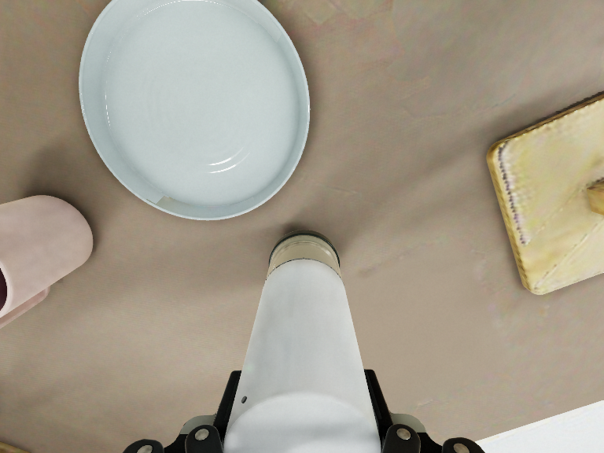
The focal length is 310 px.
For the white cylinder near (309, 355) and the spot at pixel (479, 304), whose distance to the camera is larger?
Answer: The spot at pixel (479, 304) sits farther back.
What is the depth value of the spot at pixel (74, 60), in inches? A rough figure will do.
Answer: Estimated at 10 inches.
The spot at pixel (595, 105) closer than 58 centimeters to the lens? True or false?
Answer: true
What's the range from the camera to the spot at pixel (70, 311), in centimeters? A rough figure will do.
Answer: It's about 34 centimeters away.
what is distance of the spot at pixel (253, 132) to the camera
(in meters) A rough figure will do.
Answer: About 0.27 meters.
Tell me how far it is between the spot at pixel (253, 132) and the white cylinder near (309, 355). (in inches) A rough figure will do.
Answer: I'd say 8 inches.
